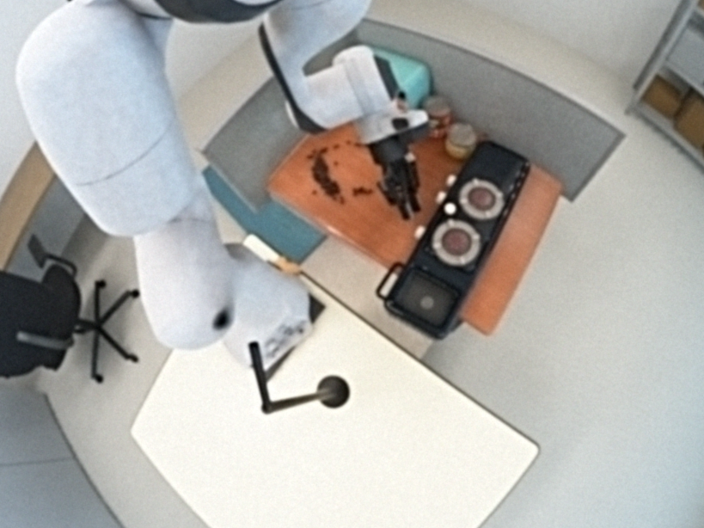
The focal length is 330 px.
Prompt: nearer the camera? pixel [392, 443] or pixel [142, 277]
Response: pixel [142, 277]

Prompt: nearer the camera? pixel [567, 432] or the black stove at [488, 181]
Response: black stove at [488, 181]

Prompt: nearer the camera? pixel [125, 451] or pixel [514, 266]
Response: pixel [514, 266]

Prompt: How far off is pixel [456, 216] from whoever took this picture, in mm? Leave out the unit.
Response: 626

